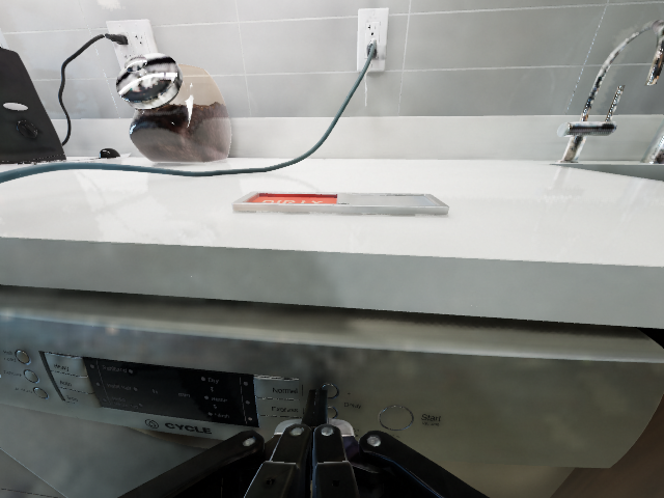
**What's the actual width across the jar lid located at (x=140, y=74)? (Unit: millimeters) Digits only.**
128

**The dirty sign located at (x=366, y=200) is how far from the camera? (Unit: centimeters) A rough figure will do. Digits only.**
21

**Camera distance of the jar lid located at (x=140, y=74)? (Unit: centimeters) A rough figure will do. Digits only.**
44

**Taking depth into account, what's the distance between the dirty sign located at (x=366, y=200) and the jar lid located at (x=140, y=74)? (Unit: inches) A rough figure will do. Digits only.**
21

